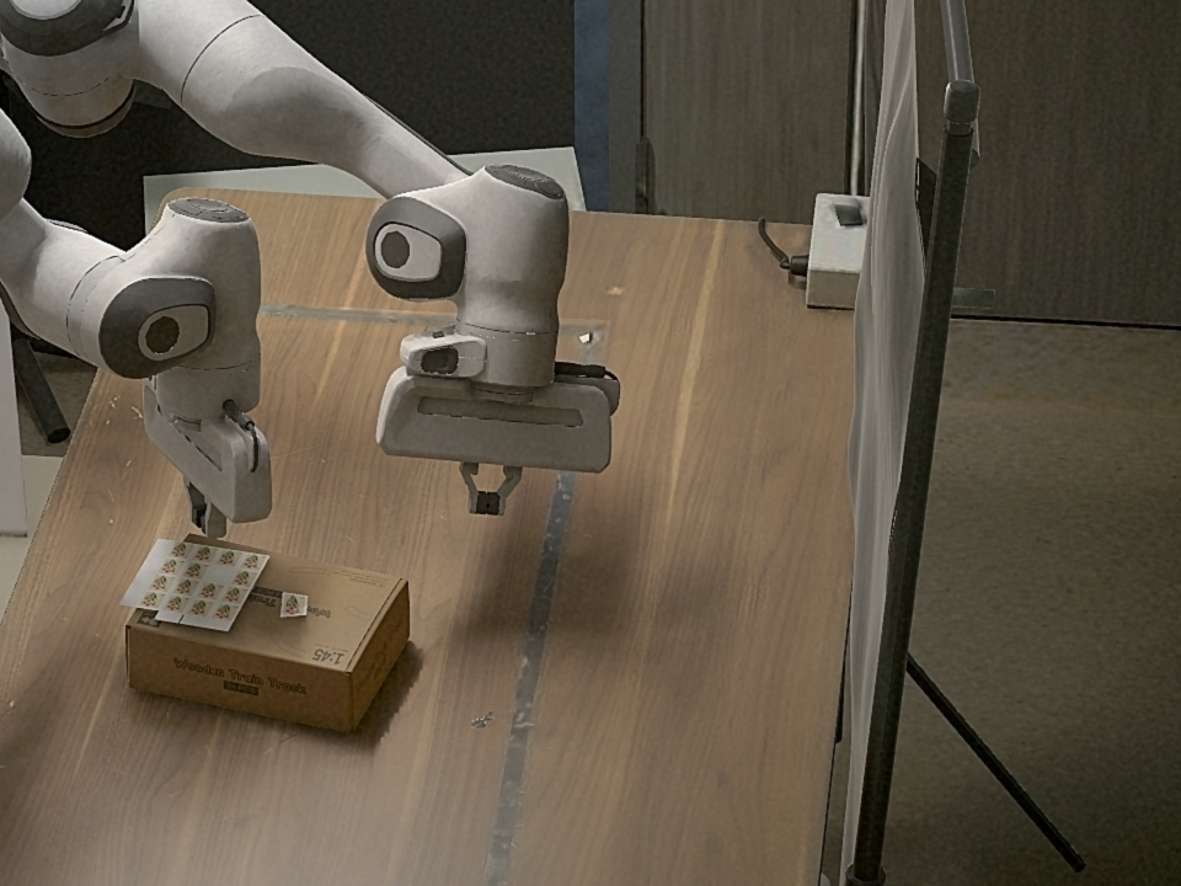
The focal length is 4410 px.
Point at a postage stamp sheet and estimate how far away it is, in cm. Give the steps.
Pixel: (207, 583)
Endpoints: (136, 574), (248, 593)
Size in pixels = sqrt((248 - 136)**2 + (593 - 574)**2) = 114 px
Actual size ~ 10.2 cm
Distance = focal length * actual size / size in pixels = 4410 * 10.2 / 114 = 394.6 cm
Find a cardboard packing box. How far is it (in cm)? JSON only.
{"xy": [369, 607], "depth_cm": 375.9}
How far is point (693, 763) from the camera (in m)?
3.688
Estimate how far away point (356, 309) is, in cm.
427.9
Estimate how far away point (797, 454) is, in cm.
405.5
